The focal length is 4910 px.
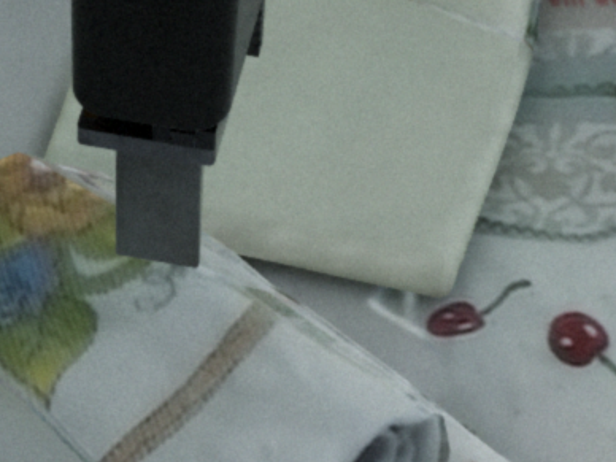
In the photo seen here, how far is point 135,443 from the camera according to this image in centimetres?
136.9

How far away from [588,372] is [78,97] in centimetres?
23.7

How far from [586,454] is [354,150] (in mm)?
133

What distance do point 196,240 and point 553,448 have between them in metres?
0.150

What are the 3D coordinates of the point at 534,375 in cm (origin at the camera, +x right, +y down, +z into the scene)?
(6.8, 4.3, 147.1)

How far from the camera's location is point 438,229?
149.4 centimetres

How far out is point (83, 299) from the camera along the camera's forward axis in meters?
1.405

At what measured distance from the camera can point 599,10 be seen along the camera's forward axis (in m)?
1.574

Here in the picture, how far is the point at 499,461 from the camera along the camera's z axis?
1394mm

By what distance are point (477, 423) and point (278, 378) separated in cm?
9.9

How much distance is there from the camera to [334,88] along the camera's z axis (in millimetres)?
1535

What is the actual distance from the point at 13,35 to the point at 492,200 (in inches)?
6.64

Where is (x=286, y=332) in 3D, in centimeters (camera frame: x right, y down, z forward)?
(-0.6, 2.9, 139.2)

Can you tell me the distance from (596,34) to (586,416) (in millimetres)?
161

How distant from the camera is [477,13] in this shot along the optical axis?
155.6cm

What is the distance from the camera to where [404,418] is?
4.493ft

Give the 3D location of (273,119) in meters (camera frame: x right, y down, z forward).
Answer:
(-0.011, -0.035, 1.526)

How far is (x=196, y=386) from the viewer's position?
138.2 centimetres
